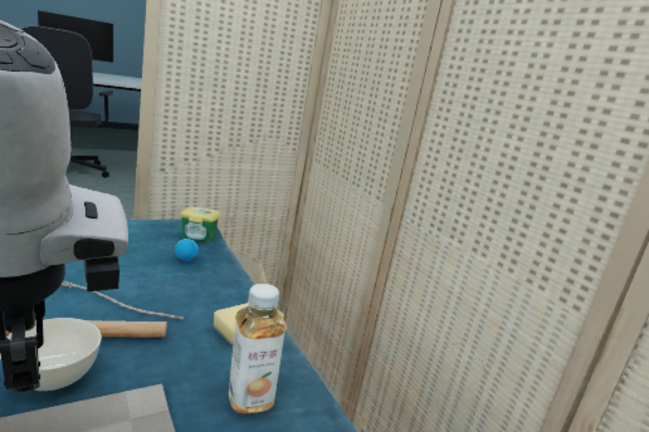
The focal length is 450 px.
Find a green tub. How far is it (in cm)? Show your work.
Location: (195, 229)
Endpoints: (182, 229), (216, 231)
Size in the image = √((216 - 182)² + (231 - 229)²) = 34 px
Physical size ≈ 8.3 cm
Distance = focal length × physical size / size in the image = 450 × 8.3 / 34 = 109.9 cm
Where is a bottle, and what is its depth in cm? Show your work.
Location: (253, 389)
Endpoints: (231, 358), (280, 362)
Size in the image = √((280 - 231)² + (362 - 358)²) = 49 px
Physical size ≈ 6.8 cm
Distance = focal length × physical size / size in the image = 450 × 6.8 / 49 = 62.4 cm
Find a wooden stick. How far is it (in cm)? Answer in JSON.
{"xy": [144, 329], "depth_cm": 73.3}
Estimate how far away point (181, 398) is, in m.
0.632
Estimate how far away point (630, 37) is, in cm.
57.6
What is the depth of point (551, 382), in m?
0.682
